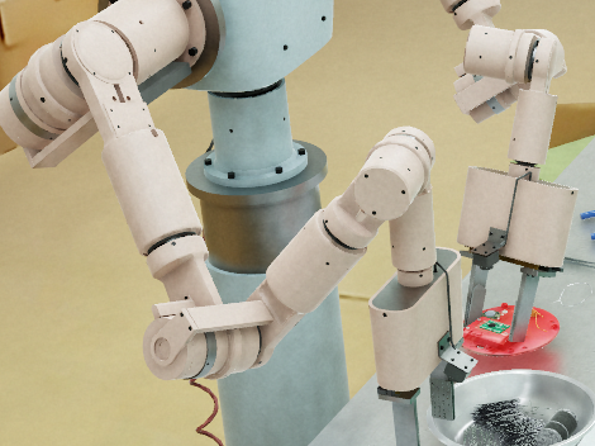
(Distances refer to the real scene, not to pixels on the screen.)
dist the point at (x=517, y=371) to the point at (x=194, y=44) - 54 cm
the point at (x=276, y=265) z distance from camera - 230 cm
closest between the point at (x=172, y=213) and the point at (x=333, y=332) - the point at (x=172, y=213)
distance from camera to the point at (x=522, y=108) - 266 cm
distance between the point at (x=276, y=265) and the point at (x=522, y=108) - 50 cm
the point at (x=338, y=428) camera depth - 259 cm
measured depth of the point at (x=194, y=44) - 259 cm
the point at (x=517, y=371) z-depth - 259 cm
